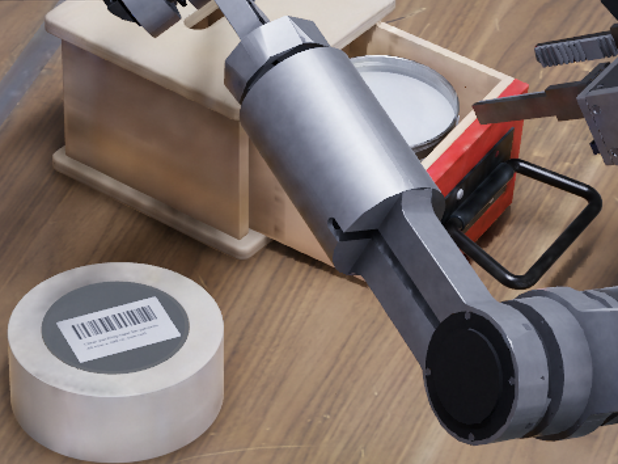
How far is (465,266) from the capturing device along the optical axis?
172.4 centimetres

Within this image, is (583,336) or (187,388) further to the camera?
(187,388)

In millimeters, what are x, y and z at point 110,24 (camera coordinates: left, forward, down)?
(115, 2222, -121)

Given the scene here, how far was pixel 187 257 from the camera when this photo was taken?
7.314ft

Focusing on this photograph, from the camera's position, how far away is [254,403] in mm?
2126

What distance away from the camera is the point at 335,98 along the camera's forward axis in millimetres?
1757

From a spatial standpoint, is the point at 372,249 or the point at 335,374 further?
the point at 335,374

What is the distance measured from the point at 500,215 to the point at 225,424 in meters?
0.25

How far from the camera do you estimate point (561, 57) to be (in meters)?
2.16

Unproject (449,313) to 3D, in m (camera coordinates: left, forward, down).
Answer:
(-0.063, 1.713, 0.037)

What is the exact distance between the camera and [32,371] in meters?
2.07

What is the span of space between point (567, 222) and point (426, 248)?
54.8cm

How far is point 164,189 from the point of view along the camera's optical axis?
2246 mm

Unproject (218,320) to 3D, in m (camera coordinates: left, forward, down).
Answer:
(0.050, 2.106, 0.049)

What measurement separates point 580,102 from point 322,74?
0.29m

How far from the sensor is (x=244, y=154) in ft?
7.19

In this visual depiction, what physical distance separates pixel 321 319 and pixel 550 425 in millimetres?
485

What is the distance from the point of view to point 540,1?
8.012ft

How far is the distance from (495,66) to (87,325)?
0.40m

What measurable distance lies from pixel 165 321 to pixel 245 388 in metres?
0.07
